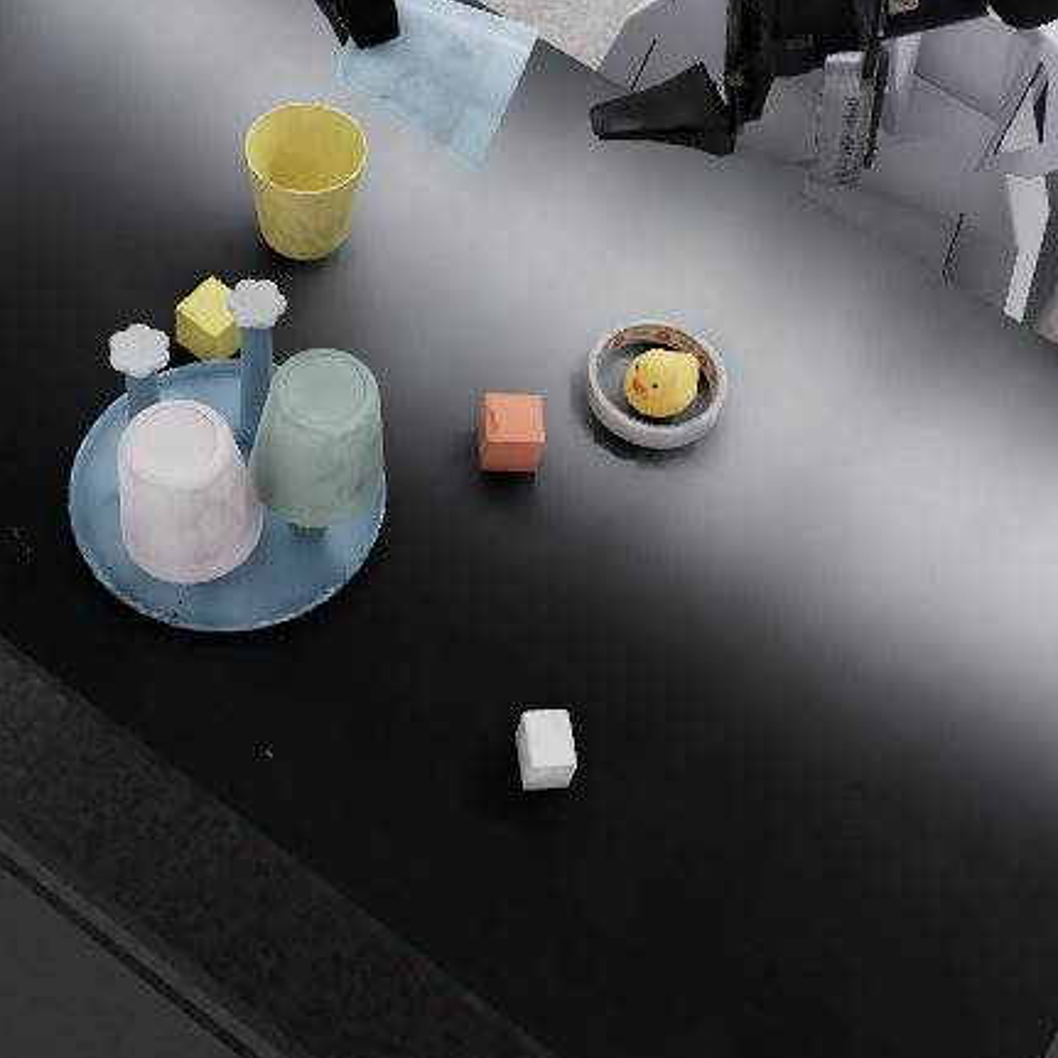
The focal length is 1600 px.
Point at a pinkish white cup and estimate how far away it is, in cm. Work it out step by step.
Position in the image: (163, 460)
Opposite edges: (120, 494), (255, 488)
Apparent size = √((255 − 120)² + (494 − 488)²) = 135 px
Real size ≈ 7.0 cm
Distance from the camera = focal length × real size ÷ apparent size = 1600 × 7.0 ÷ 135 = 83.0 cm
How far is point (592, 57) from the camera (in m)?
2.11
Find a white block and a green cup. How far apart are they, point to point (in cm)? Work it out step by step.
White block: at (551, 735), depth ≈ 86.4 cm
Green cup: at (303, 482), depth ≈ 85.5 cm
Difference across the image ≈ 19.0 cm
Depth difference = 86.4 − 85.5 = 0.9 cm
Straight-line distance = √(difference across the image² + depth difference²) = √(19.0² + 0.9²) = 19.0 cm
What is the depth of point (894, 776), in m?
0.91
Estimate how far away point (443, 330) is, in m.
1.04
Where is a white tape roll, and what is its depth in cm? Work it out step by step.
Position in the image: (678, 435)
Opposite edges: (589, 361), (721, 405)
Apparent size = √((721 − 589)² + (405 − 361)²) = 139 px
Real size ≈ 8.8 cm
Distance from the camera = focal length × real size ÷ apparent size = 1600 × 8.8 ÷ 139 = 101.3 cm
